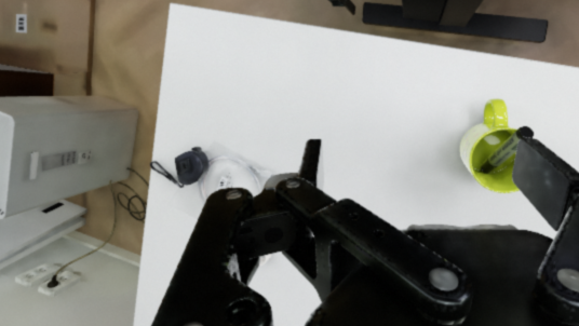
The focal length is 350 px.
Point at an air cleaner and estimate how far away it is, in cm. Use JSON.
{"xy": [16, 146], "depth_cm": 104.4}
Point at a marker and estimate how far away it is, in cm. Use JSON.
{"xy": [512, 140], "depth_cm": 43.4}
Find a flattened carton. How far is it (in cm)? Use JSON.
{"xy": [42, 22], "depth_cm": 156.4}
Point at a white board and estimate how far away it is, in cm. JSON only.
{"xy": [30, 248], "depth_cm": 142.9}
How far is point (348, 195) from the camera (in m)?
0.596
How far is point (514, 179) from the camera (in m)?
0.157
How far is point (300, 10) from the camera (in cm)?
131.9
